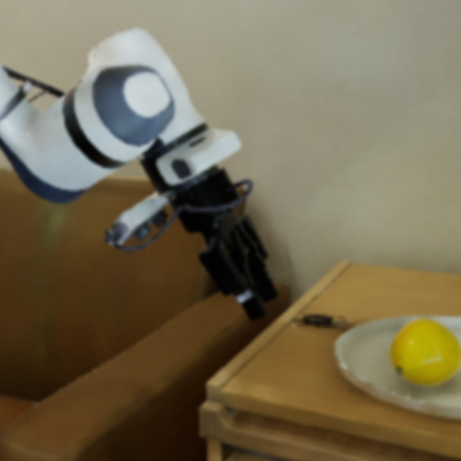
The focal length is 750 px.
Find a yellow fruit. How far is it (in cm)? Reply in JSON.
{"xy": [426, 362], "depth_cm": 78.2}
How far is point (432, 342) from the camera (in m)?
0.78
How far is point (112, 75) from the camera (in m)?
0.75
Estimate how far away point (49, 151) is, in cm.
78.9
